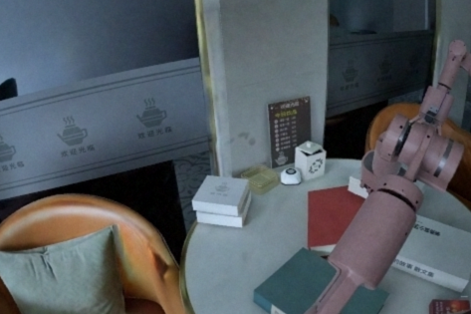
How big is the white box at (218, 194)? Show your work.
Real size: about 12.5 cm
Endpoints: (197, 191), (244, 198)
Apparent size = sqrt((244 - 197)^2 + (198 - 191)^2) = 48 px
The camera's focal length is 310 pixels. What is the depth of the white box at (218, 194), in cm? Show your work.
Depth = focal length * real size / apparent size = 310 * 12.5 / 48 = 80.7 cm
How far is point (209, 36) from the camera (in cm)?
81.6
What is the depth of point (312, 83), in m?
0.946
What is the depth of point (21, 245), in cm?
75.9
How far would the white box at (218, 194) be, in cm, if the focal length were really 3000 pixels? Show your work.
Depth = focal length * real size / apparent size = 3000 * 12.5 / 48 = 781.2 cm
